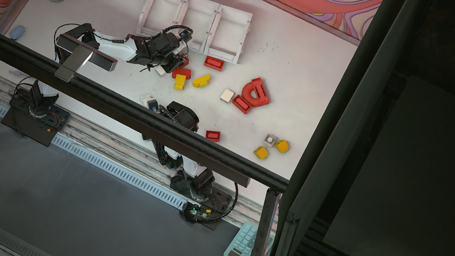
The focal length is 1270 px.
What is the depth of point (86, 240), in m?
4.05
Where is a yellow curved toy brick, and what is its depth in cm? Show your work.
Location: (204, 78)
Endpoints: (192, 85), (209, 78)
Span in the image = √((209 - 192)² + (85 - 78)²) = 18 px
Actual span ≈ 6.2 cm
Depth = focal length × actual span / span in the image = 1270 × 6.2 / 18 = 437.4 cm
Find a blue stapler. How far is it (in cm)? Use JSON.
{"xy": [14, 35], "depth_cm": 429.2}
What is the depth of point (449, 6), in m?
3.98
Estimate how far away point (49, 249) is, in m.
4.03
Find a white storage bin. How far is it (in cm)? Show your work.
Location: (231, 22)
Endpoints: (220, 59), (237, 8)
Span in the image = √((237 - 220)² + (59 - 8)²) = 54 px
Actual span ≈ 18.6 cm
Depth = focal length × actual span / span in the image = 1270 × 18.6 / 54 = 437.4 cm
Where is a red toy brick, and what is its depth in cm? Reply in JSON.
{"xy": [174, 74], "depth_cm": 427.9}
